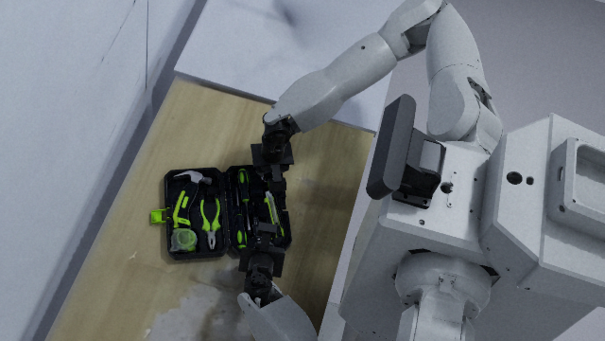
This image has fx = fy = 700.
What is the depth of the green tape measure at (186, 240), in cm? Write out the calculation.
Physical span ~ 6.4 cm
Endpoints: (171, 240), (197, 240)
Apparent span = 197 - 171 = 26 px
Depth = focal length * physical span / apparent span = 700 * 6.4 / 26 = 172.3 cm
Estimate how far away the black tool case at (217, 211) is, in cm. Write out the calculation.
Physical span ~ 29.3 cm
Endpoints: (151, 216), (266, 208)
Apparent span = sqrt((266 - 151)**2 + (216 - 208)**2) = 115 px
Depth = focal length * physical span / apparent span = 700 * 29.3 / 115 = 178.3 cm
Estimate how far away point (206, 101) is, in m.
2.001
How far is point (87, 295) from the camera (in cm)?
167.1
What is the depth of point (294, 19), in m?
2.196
